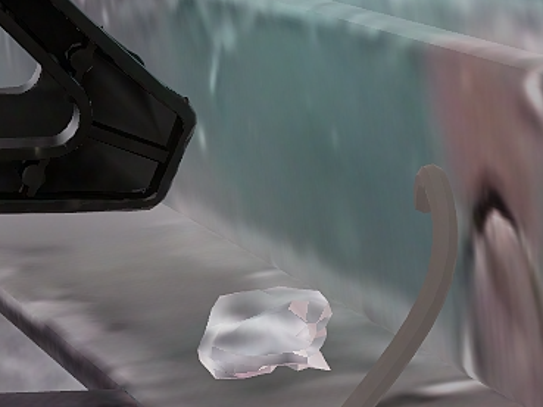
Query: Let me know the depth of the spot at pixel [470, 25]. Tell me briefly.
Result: 0.322 m or so.
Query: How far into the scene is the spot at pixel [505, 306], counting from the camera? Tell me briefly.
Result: About 0.314 m.
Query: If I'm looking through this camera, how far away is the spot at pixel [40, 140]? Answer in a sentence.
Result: That's 0.309 m.
